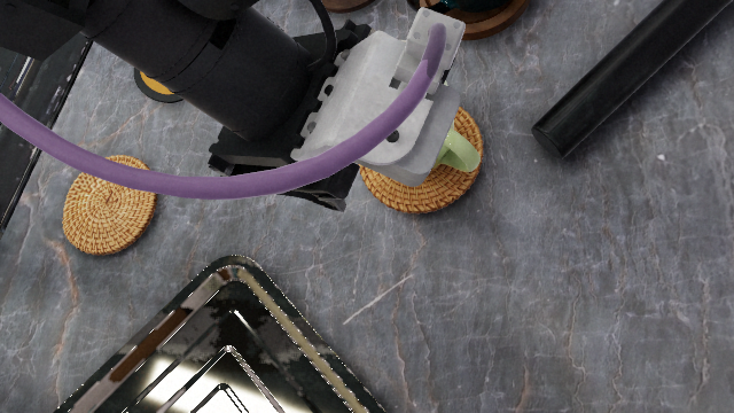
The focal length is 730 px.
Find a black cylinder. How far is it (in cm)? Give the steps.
Pixel: (626, 71)
Opposite edges: (612, 48), (644, 82)
Apparent size = √((644 − 612)² + (82 − 48)²) = 47 px
True size ≈ 3.7 cm
Distance = focal length × true size ÷ apparent size = 730 × 3.7 ÷ 47 = 57.5 cm
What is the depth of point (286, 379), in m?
0.594
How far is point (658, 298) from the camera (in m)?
0.542
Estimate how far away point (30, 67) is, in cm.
78.8
